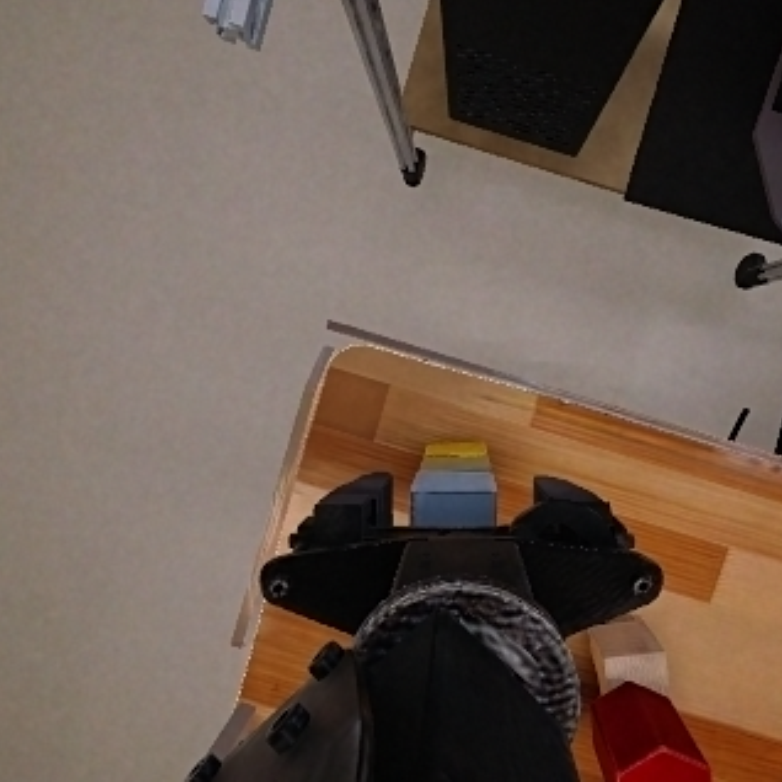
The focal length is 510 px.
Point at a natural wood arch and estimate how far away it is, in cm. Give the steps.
Position in the image: (613, 645)
Endpoints: (595, 664), (666, 656)
Span in the image = √((666 - 595)² + (664 - 656)²) = 71 px
True span ≈ 3.4 cm
Distance = focal length × true span / span in the image = 510 × 3.4 / 71 = 24.4 cm
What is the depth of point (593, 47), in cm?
40.0
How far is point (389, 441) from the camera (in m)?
0.259
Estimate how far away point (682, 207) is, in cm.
20.9
